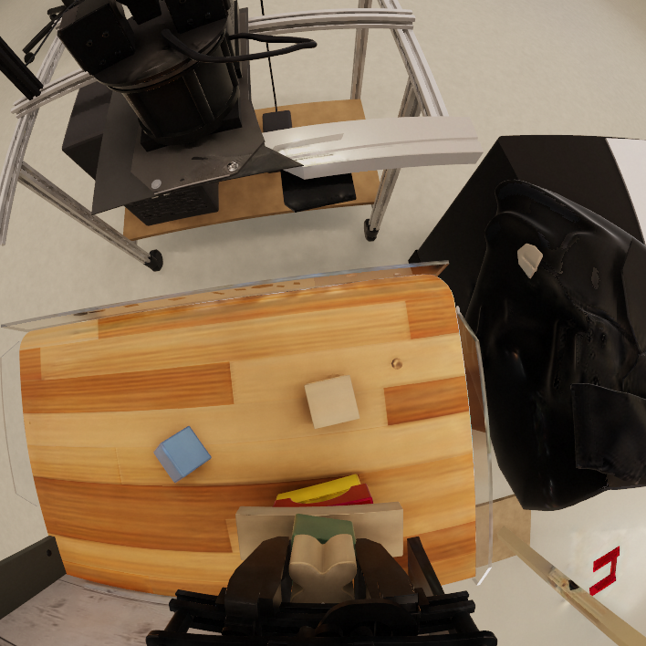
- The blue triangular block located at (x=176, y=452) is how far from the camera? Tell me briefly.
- 229 millimeters or so.
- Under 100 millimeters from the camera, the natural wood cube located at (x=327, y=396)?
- No.
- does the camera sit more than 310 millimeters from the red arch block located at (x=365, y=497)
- No.
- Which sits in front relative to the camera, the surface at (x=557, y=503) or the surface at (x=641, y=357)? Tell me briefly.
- The surface at (x=641, y=357), it seems.
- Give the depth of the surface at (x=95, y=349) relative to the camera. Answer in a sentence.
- The surface at (x=95, y=349) sits about 255 millimeters away.
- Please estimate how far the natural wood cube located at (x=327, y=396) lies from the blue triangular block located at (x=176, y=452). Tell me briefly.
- Around 117 millimeters, point to point.
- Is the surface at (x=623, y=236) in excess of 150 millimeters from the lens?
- Yes.
